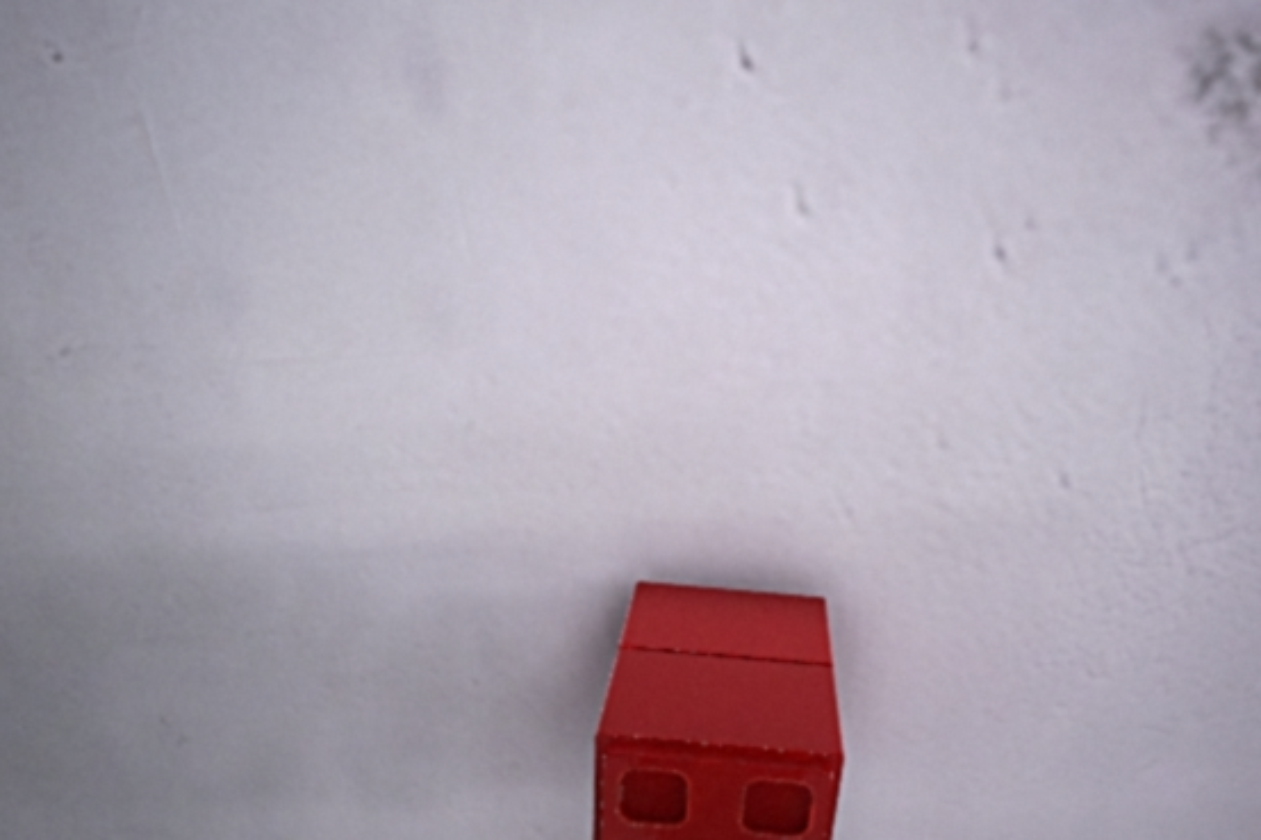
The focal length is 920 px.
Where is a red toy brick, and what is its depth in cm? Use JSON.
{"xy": [702, 613], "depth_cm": 14.1}
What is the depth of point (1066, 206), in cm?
12.4
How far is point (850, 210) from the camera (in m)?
0.126
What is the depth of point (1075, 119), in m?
0.120
